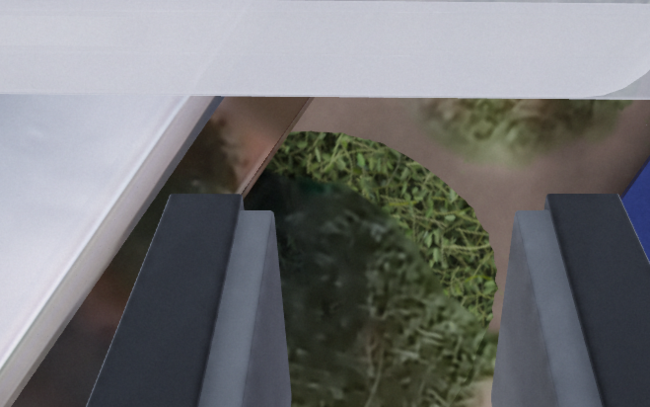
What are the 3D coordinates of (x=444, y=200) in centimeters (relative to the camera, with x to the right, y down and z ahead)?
(13.6, -0.4, 93.6)

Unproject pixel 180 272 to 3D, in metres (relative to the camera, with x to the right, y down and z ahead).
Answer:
(-0.012, 0.006, 0.068)

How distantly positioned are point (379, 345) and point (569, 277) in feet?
2.741

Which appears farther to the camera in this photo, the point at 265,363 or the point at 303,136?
the point at 303,136

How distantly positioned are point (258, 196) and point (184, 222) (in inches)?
34.04

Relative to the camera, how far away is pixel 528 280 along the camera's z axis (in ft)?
0.224

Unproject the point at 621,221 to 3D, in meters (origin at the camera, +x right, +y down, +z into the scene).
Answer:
(0.026, 0.002, 0.071)

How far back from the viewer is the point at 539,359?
6.4 centimetres

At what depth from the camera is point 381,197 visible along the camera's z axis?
36.59 inches

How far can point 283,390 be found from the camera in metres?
0.084

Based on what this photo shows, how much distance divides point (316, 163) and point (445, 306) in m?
0.217

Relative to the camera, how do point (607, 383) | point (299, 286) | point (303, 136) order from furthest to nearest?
point (303, 136)
point (299, 286)
point (607, 383)

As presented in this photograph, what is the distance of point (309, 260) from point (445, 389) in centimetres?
21.9

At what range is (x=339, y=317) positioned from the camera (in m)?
0.877

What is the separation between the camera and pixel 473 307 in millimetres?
933

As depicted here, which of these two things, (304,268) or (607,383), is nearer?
(607,383)

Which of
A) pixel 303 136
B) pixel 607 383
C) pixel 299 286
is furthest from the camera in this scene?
pixel 303 136

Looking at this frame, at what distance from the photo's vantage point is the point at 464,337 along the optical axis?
0.933 m

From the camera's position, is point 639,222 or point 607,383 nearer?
point 607,383

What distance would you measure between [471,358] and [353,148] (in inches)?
10.82

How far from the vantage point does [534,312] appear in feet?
0.216

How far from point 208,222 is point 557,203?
0.031 m

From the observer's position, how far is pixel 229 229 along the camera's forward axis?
7.3 centimetres
